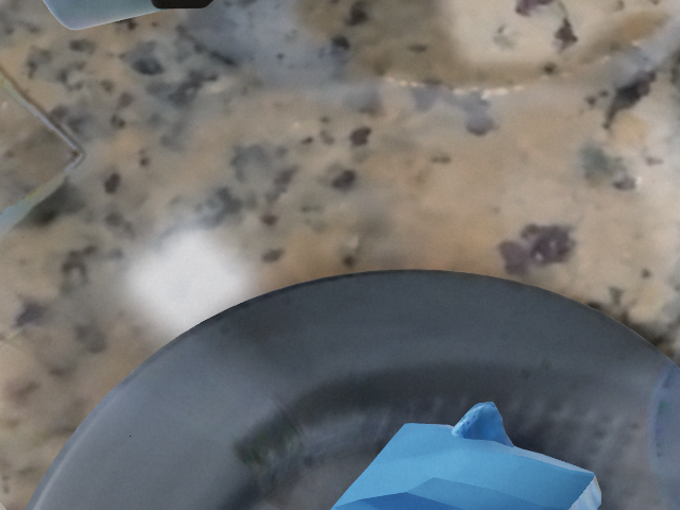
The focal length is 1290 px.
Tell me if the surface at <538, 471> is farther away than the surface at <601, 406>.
No
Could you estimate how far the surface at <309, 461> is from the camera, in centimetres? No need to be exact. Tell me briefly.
Approximately 33 cm.
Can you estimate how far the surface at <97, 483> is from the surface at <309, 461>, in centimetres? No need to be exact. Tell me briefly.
Roughly 6 cm.
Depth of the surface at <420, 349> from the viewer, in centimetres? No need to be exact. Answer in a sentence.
I'd estimate 34 cm.
